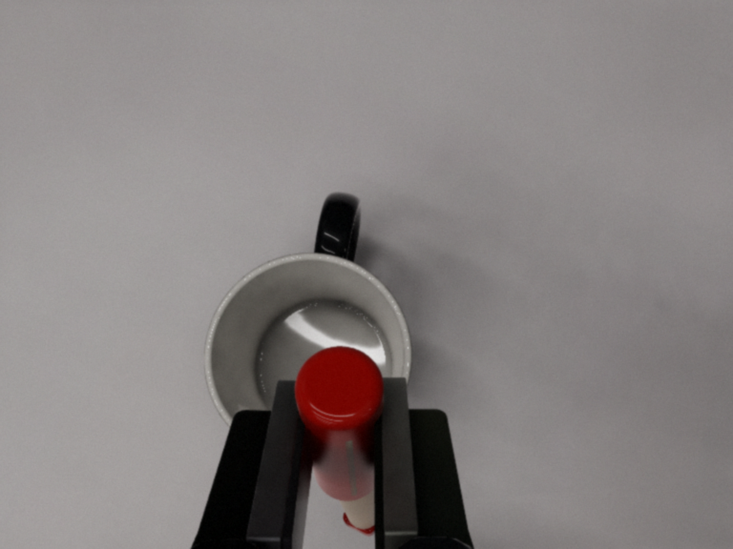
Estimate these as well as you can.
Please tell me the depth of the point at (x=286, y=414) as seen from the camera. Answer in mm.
About 104 mm

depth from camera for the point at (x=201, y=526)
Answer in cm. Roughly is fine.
About 9 cm

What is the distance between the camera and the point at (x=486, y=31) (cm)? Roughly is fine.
About 38 cm

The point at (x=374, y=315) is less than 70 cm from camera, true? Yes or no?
Yes

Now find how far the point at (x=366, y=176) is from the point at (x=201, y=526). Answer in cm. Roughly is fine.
About 29 cm

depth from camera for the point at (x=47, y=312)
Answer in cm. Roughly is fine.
About 34 cm

